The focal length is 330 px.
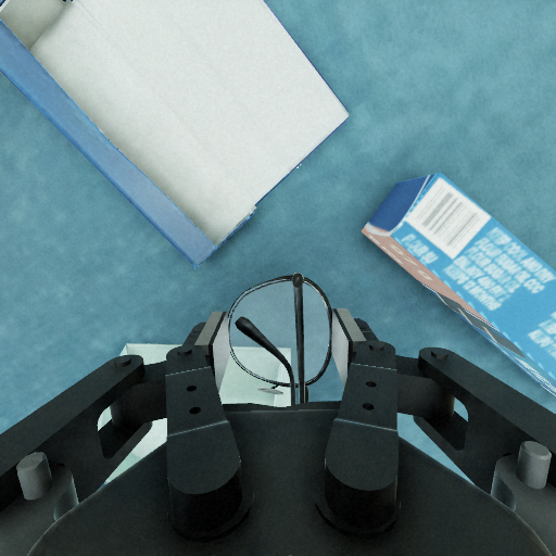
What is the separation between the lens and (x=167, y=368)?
10.1 cm

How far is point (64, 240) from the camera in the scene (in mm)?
233

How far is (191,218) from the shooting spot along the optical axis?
229mm

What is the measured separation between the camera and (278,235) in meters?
0.237

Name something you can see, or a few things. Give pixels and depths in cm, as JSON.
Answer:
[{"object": "black eyeglasses", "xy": [282, 314], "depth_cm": 15.4}]

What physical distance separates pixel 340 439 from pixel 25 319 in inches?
10.76

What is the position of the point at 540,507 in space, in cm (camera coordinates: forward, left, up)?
(6.2, -4.9, -4.3)

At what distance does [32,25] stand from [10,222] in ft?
0.397

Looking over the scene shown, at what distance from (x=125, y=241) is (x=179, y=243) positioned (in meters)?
0.060

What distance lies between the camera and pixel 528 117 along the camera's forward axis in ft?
0.731

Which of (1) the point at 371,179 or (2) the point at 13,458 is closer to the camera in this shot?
(2) the point at 13,458

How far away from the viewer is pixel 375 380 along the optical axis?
0.083 m

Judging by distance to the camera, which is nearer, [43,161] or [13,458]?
[13,458]

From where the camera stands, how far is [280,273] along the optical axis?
0.245 meters

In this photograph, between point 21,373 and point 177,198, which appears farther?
point 21,373

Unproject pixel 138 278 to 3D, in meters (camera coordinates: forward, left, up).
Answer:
(0.242, 0.102, 0.000)

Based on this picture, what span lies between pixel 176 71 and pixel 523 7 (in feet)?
0.722

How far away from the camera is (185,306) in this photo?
9.79 inches
